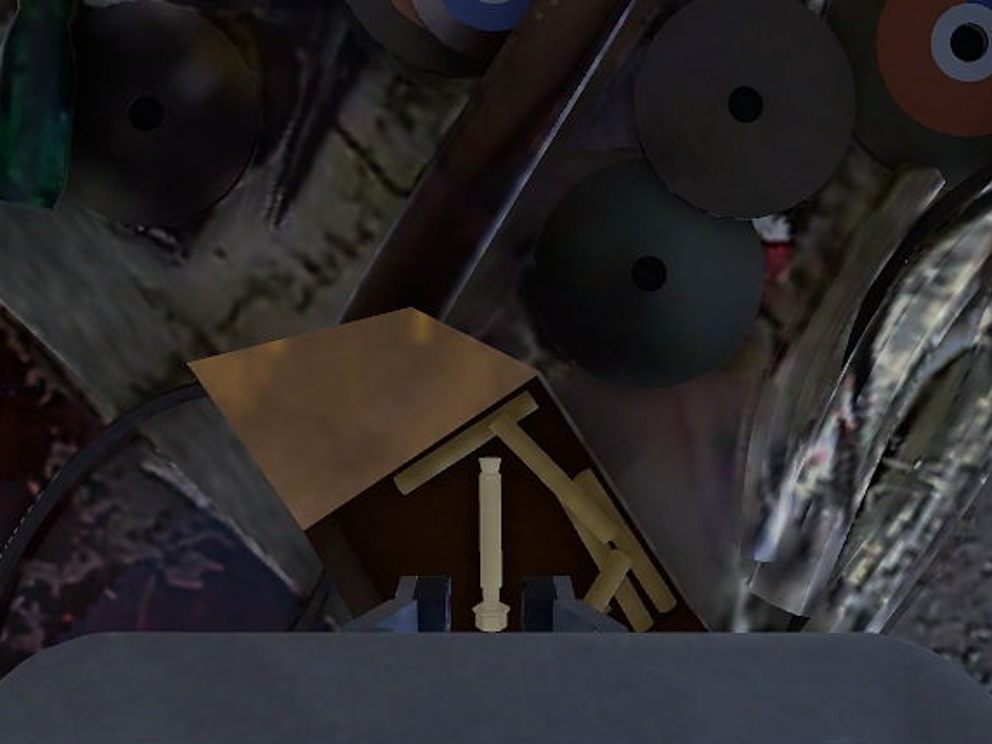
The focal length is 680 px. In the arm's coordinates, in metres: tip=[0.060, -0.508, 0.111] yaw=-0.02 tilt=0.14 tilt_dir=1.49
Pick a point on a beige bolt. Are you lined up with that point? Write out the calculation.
Beige bolt: pixel (489, 536)
Spot straight below the gripper: (486, 554)
Offset right in the picture ~ 0.002 m
Offset up in the picture ~ 0.007 m
Picture right, in the arm's axes = (cos(yaw), sin(yaw)) = (cos(-0.02), sin(-0.02)) = (1.000, -0.020)
Picture up, in the arm's axes = (-sin(yaw), cos(yaw)) = (0.020, 1.000)
Move = offset right * picture right + offset up * picture up = 0.002 * (1.000, -0.020) + 0.007 * (0.020, 1.000) = (0.002, 0.007) m
Goal = tip + move = (0.060, -0.508) + (0.002, 0.007) = (0.062, -0.501) m
Distance to move = sqrt(0.002**2 + 0.007**2) = 0.007 m
Lined up (within 0.02 m)? 0.007 < 0.02, so yes
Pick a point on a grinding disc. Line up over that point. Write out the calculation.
Grinding disc: pixel (713, 118)
Spot straight below the gripper: (486, 554)
Offset right in the picture ~ 0.086 m
Offset up in the picture ~ 0.164 m
Picture right, in the arm's axes = (cos(yaw), sin(yaw)) = (cos(-0.02), sin(-0.02)) = (1.000, -0.020)
Picture up, in the arm's axes = (-sin(yaw), cos(yaw)) = (0.020, 1.000)
Move = offset right * picture right + offset up * picture up = 0.086 * (1.000, -0.020) + 0.164 * (0.020, 1.000) = (0.089, 0.162) m
Goal = tip + move = (0.060, -0.508) + (0.089, 0.162) = (0.149, -0.346) m
Distance to move = sqrt(0.089**2 + 0.162**2) = 0.185 m
Already lined up (within 0.02 m)? 0.185 >= 0.02, so no
